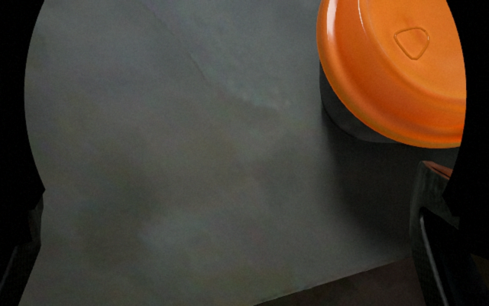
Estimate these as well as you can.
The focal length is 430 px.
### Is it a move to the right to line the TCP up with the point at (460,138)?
yes

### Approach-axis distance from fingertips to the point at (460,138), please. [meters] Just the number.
0.049

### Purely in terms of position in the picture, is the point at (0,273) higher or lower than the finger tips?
lower

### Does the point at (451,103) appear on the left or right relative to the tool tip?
right

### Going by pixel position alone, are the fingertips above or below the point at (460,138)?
below

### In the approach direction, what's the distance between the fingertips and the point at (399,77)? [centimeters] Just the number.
4.5

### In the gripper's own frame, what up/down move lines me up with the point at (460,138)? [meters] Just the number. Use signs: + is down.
0.014

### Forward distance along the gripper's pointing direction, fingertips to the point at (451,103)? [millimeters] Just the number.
41

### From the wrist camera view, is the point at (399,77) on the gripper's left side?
no

